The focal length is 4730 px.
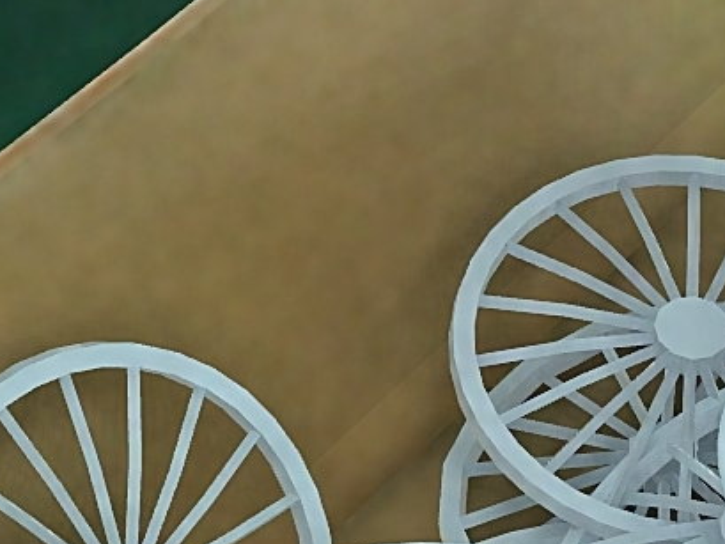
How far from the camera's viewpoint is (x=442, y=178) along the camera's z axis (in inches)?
20.43

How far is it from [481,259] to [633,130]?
3.5 cm

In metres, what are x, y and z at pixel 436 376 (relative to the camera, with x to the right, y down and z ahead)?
(0.008, 0.012, 0.529)

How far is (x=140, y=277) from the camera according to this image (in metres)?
0.49

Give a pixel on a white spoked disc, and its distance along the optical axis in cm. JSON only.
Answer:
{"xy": [685, 337], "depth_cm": 50.7}

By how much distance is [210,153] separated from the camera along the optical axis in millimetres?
490

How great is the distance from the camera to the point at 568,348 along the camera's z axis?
50.8 cm

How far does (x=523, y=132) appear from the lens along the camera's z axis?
1.728 ft

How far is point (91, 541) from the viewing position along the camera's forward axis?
0.47 metres

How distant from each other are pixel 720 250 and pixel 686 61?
0.073 ft

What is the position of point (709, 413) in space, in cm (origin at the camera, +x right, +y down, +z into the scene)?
(3.7, 1.5, 50.3)

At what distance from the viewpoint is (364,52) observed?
1.649 feet

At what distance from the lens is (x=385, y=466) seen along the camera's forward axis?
52.8 centimetres
